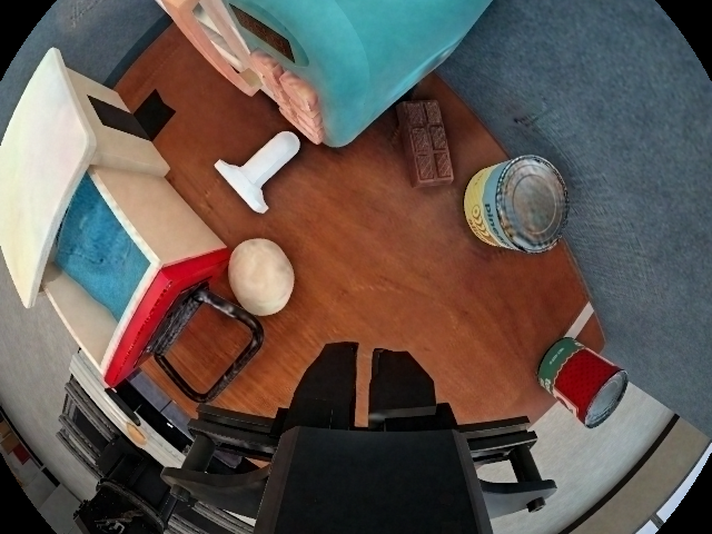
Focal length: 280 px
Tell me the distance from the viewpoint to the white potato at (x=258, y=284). 167 millimetres or so.
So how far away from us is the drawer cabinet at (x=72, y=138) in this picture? Somewhere near 82 millimetres.
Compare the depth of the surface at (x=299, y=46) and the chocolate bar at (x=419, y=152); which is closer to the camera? The surface at (x=299, y=46).
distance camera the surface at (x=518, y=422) 62 millimetres or so.
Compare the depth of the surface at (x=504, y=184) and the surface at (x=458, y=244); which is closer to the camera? The closer one is the surface at (x=504, y=184).
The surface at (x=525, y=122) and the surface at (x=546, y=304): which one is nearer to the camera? That would be the surface at (x=525, y=122).
